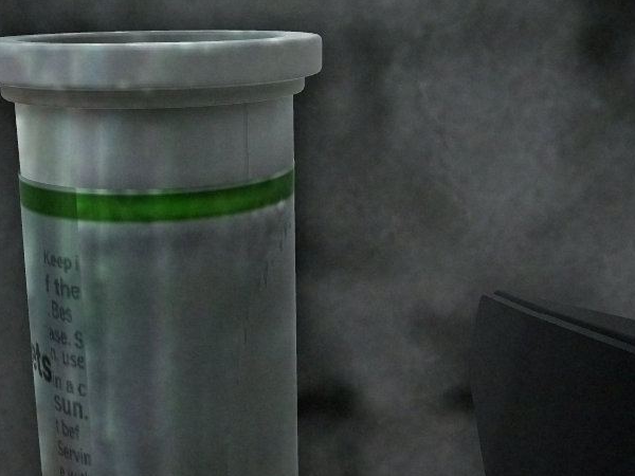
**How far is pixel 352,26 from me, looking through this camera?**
around 0.112 m

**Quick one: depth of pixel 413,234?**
around 0.118 m

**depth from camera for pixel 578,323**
around 0.066 m

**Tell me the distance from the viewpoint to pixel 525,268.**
around 0.119 m

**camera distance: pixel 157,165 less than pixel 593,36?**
yes

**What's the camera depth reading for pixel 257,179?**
around 0.090 m

